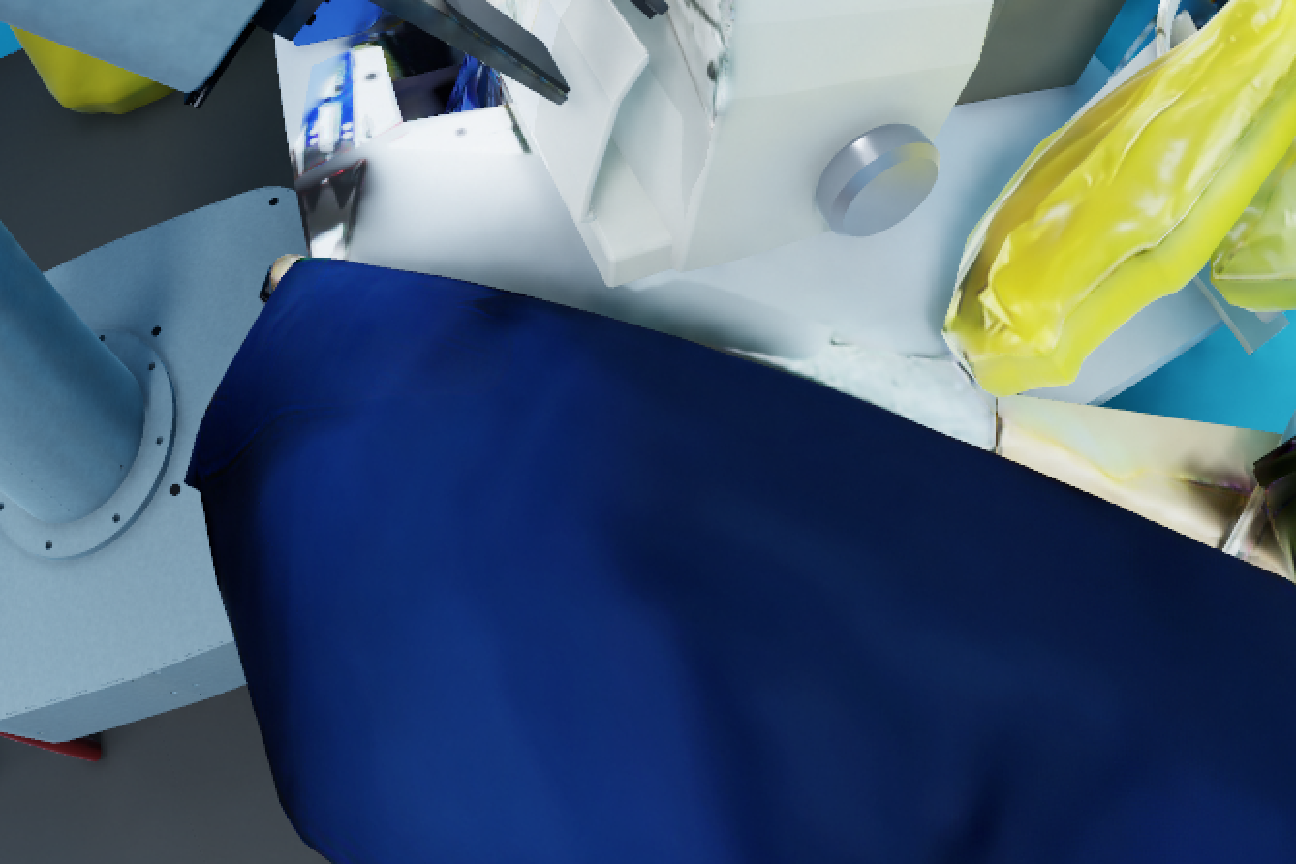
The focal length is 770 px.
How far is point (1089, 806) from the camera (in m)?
0.181
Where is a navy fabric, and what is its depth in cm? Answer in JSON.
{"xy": [570, 617], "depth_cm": 17.7}
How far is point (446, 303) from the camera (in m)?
0.231
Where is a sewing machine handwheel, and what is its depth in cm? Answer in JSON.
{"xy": [863, 177], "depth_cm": 26.9}
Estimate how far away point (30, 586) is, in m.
0.481
